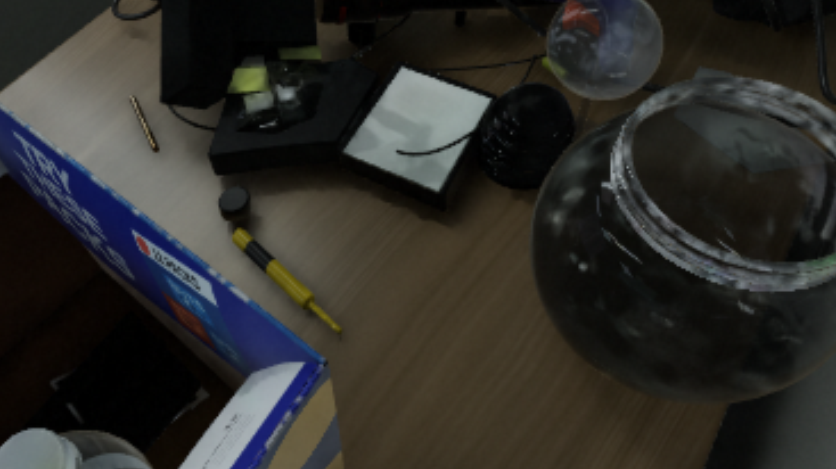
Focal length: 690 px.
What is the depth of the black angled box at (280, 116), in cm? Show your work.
True size ≈ 10.7 cm
Edge pixels: (221, 114), (354, 120)
Apparent size = √((354 − 221)² + (120 − 114)²) = 133 px
Depth = focal length × true size / apparent size = 690 × 10.7 / 133 = 55.5 cm
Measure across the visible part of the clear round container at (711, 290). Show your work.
True size ≈ 17.8 cm
Edge pixels: (668, 400), (739, 77)
Apparent size = √((739 − 668)² + (400 − 77)²) = 331 px
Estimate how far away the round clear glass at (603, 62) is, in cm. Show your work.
True size ≈ 7.2 cm
Edge pixels: (559, 9), (629, 93)
Apparent size = √((629 − 559)² + (93 − 9)²) = 109 px
Depth = focal length × true size / apparent size = 690 × 7.2 / 109 = 45.6 cm
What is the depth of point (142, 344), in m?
0.415
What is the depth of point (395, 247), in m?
0.500
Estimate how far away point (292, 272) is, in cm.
49.2
